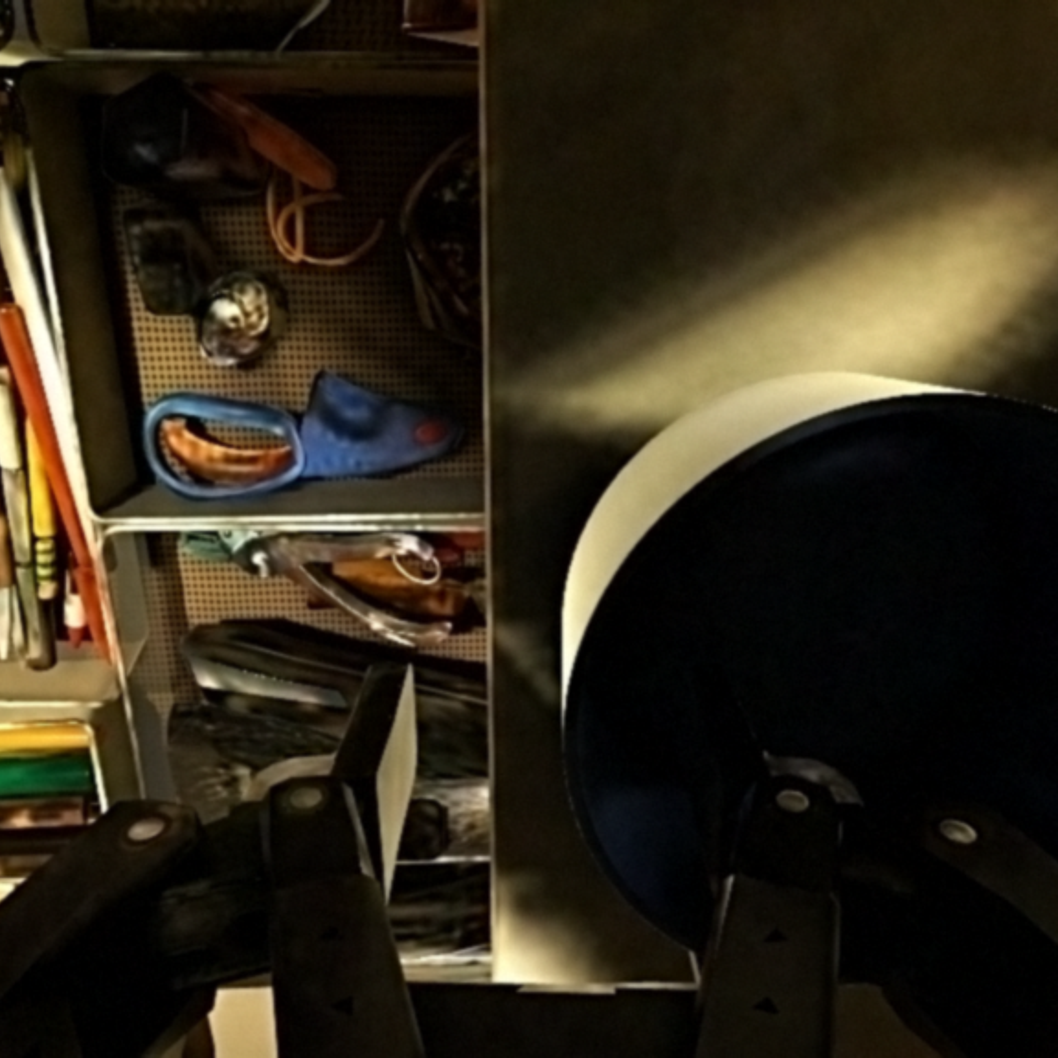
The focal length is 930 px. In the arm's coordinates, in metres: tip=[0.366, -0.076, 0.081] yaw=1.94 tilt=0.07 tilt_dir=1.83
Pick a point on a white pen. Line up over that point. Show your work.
White pen: pixel (33, 309)
Going straight down, the gripper lands at: (532, 631)
Gap right in the image ~ -0.155 m
Gap up in the image ~ 0.053 m
Image right, in the arm's axes = (cos(yaw), sin(yaw)) = (cos(1.94), sin(1.94)) = (-0.361, 0.933)
Image up, in the arm's axes = (-sin(yaw), cos(yaw)) = (-0.933, -0.361)
Move = gap right * image right + gap up * image up = -0.155 * (-0.361, 0.933) + 0.053 * (-0.933, -0.361) = (0.007, -0.164) m
New position = tip + move = (0.366, -0.076) + (0.007, -0.164) = (0.373, -0.240) m
Distance to move = sqrt(0.007**2 + (-0.164)**2) = 0.164 m
Lined up already (within 0.02 m)? 0.164 >= 0.02, so no
